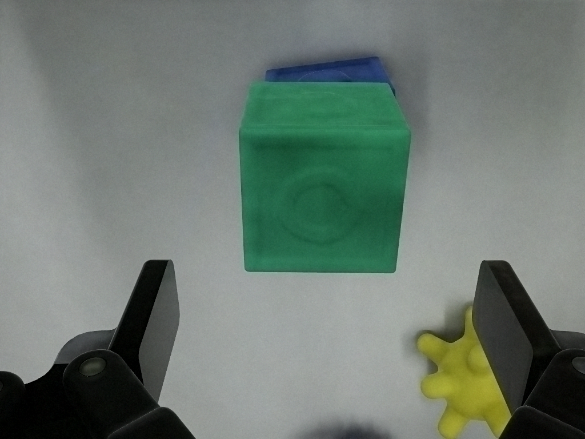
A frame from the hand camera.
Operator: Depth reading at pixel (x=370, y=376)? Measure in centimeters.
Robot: 37
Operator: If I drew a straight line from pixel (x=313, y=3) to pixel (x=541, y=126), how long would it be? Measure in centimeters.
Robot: 13
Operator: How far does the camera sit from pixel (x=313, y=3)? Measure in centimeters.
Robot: 26
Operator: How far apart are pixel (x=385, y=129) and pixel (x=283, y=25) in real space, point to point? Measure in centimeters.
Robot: 11
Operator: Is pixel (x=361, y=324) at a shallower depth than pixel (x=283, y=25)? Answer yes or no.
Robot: No
